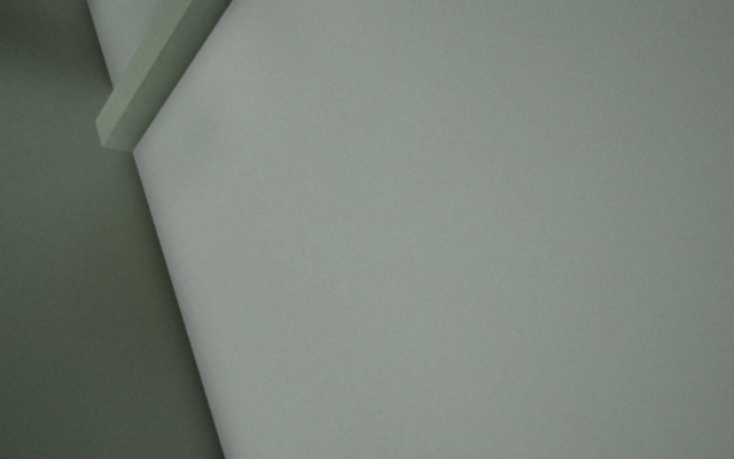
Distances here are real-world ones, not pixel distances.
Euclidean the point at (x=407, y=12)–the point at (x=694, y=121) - 0.107 m
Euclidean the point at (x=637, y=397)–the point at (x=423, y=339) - 0.069 m
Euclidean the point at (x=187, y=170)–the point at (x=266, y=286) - 0.089 m
